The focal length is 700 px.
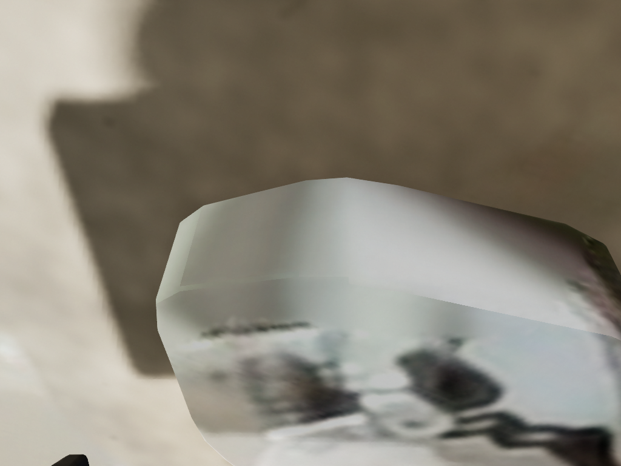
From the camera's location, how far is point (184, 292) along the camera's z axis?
4.35 inches

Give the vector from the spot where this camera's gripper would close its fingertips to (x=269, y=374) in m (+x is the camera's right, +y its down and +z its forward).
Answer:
(-0.016, -0.015, 0.009)

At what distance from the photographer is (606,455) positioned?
0.420 ft

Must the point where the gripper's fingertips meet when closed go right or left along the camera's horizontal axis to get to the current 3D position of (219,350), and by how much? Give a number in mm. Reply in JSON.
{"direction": "left", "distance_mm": 25}

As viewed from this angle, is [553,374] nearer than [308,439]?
Yes

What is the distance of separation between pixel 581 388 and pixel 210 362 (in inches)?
2.45

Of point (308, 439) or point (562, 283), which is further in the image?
point (308, 439)

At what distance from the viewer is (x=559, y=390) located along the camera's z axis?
0.12 metres

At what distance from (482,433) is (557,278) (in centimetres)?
3.2

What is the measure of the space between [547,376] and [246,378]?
51mm

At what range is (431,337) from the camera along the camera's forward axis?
10.9 cm

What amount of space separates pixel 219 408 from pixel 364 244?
0.151 feet

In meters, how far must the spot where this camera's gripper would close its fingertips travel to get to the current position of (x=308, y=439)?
0.02

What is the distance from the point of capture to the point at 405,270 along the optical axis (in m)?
0.11

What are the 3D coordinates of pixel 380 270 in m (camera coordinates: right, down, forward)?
(0.010, 0.006, 0.105)

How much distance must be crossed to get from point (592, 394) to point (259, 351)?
0.06 m

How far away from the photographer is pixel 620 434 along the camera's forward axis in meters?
0.12

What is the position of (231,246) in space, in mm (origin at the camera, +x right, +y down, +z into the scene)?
(-13, 2, 116)

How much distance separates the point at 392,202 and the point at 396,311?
0.075 feet

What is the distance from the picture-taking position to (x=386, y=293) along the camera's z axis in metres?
0.10

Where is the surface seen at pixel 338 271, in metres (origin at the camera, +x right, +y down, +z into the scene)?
(0.004, 0.006, 0.104)

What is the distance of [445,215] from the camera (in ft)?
0.40

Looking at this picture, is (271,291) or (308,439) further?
(308,439)

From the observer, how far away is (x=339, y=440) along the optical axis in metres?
0.14
